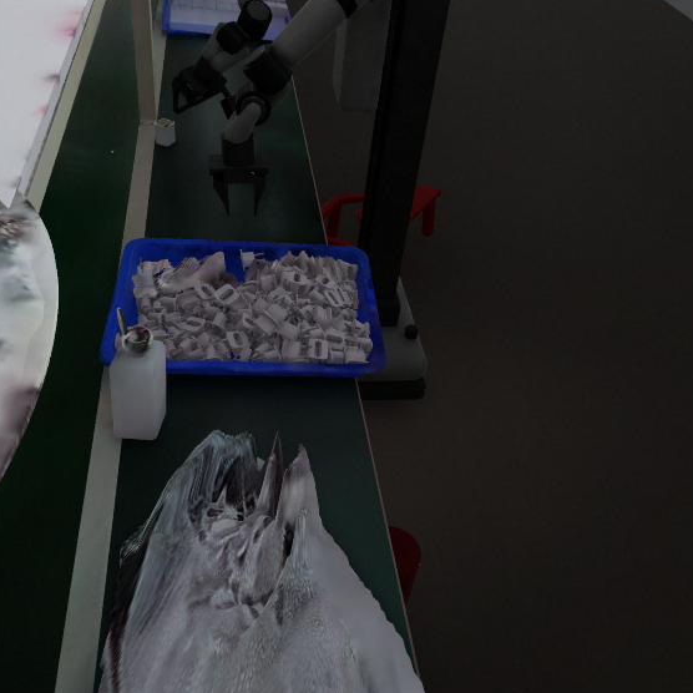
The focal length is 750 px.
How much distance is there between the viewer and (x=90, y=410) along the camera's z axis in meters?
1.092

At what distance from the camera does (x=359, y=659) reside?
799mm

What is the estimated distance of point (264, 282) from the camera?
124.4 centimetres

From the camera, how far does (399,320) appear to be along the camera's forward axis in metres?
2.270

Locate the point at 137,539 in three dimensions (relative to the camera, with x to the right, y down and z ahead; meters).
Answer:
(-0.256, 0.236, 0.919)

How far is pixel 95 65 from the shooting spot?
2039mm

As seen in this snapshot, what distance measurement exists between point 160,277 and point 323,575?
0.662m

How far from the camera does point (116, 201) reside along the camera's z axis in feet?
5.020

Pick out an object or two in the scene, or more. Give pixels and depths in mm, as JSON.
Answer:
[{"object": "white dispenser bottle", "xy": [132, 379], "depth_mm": 977}, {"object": "beige post", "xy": [142, 43], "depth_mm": 1694}]

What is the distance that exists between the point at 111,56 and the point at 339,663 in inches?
73.20

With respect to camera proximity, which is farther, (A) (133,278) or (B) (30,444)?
(A) (133,278)

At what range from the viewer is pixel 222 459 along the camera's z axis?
1.004m

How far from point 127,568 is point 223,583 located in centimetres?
12.2

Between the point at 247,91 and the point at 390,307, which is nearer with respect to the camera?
the point at 247,91

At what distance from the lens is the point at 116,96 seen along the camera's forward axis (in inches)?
74.98

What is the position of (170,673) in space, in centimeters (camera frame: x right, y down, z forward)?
(-17.9, 33.2, 76.1)

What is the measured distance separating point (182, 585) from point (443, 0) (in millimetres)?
1377
